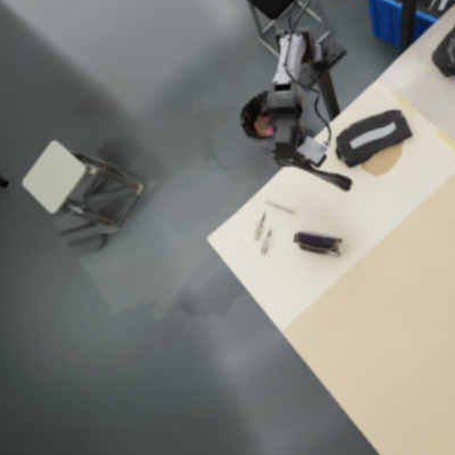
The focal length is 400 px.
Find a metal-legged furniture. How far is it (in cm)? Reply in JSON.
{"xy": [67, 174], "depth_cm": 209.2}
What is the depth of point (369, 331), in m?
1.308
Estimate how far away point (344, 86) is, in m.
2.275
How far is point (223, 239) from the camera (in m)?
1.502
